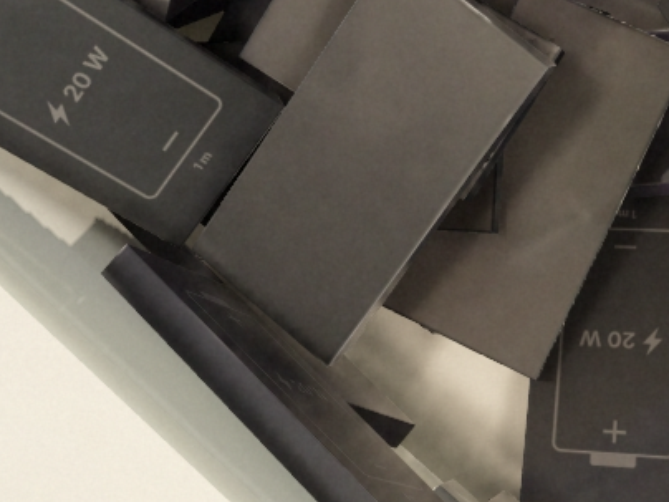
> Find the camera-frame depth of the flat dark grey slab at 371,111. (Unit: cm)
Around 66.5 centimetres.
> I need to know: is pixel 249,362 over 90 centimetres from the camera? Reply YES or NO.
NO
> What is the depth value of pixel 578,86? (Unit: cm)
Approximately 71.6 centimetres.
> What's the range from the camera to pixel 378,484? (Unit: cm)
Pixel 378,484 sits about 58.1 centimetres away.
